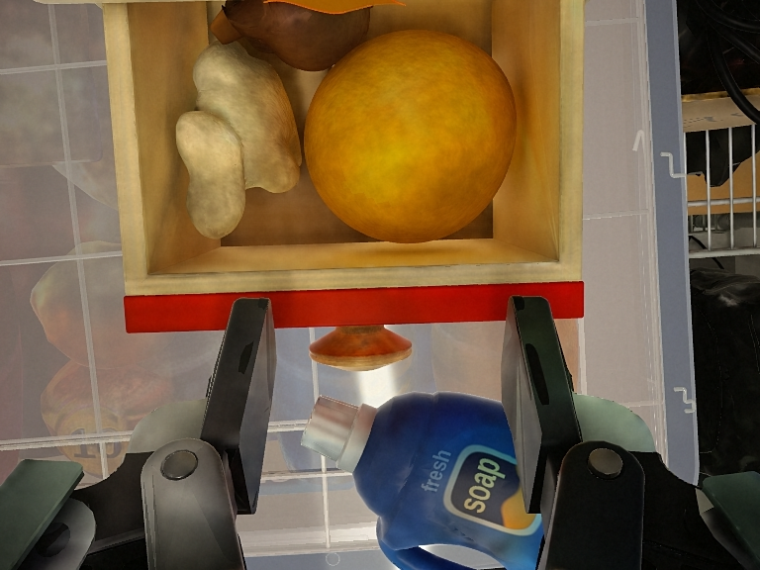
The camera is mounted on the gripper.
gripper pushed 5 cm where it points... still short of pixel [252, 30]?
Yes

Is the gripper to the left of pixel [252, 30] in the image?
No

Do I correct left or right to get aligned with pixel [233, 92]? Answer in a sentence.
To bring the tool in line with pixel [233, 92], nudge it left.

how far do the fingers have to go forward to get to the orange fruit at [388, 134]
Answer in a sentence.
Projected onto the approach axis, the distance from the fingertips to the orange fruit at [388, 134] comes to 6.2 cm.

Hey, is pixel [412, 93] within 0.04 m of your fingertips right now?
No

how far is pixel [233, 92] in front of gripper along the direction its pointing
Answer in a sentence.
Along the gripper's pointing direction, pixel [233, 92] lies ahead of the fingertips by 8.0 cm.

